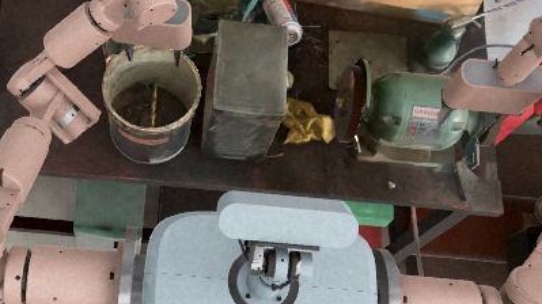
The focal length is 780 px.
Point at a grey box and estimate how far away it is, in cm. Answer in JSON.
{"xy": [239, 63], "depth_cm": 151.4}
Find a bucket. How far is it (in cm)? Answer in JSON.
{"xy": [151, 60], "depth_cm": 161.6}
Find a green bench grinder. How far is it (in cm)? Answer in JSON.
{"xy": [404, 121], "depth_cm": 155.0}
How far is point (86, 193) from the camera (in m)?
2.05
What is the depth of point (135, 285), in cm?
105.1
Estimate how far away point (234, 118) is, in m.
1.51
